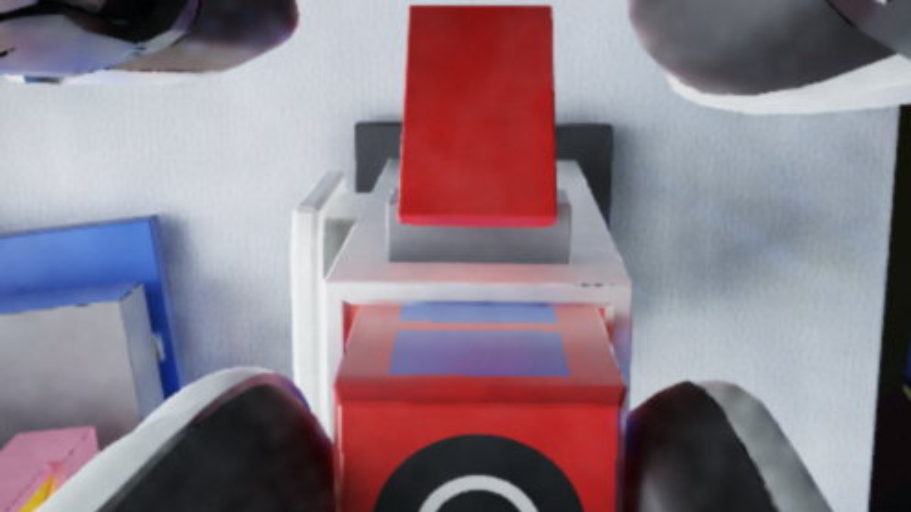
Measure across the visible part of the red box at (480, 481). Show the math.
True span ≈ 2.9 cm
Edges: (334, 479), (624, 484)
Apparent span = sqrt((624 - 334)^2 + (484 - 479)^2) = 290 px
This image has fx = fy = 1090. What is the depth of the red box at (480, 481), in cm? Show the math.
Depth = focal length * true span / apparent span = 1090 * 2.9 / 290 = 10.9 cm
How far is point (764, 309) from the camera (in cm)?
22.9
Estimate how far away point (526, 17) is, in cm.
13.6
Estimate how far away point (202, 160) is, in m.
0.23
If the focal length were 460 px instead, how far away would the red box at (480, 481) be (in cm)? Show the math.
Depth = focal length * true span / apparent span = 460 * 2.9 / 290 = 4.6 cm
